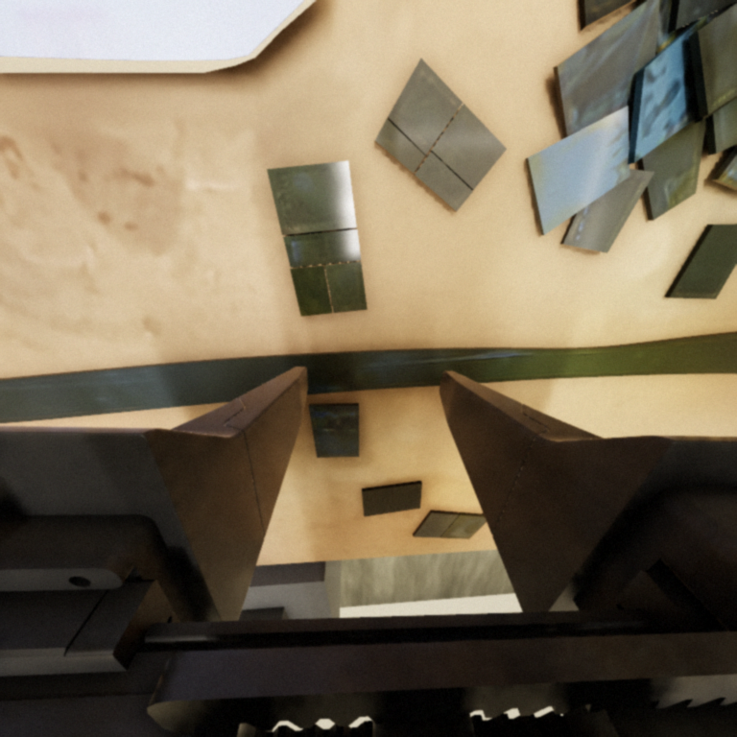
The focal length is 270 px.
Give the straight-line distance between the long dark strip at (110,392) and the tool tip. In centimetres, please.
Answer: 12.9 cm
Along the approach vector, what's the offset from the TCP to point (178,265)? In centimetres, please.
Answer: 2.3 cm
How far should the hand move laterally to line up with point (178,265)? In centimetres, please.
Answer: Left by 7.9 cm
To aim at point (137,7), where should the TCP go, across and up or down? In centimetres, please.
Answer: Left by 6.4 cm; up by 10.9 cm
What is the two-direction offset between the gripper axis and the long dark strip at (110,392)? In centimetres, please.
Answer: Left by 12.7 cm; down by 1.4 cm
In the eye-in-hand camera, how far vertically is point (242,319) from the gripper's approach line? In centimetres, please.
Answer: Up by 2.0 cm
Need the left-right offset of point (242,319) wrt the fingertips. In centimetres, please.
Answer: Left by 5.8 cm
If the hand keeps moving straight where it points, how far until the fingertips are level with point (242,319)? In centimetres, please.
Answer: 2.3 cm
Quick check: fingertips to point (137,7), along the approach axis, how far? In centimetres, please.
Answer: 1.4 cm
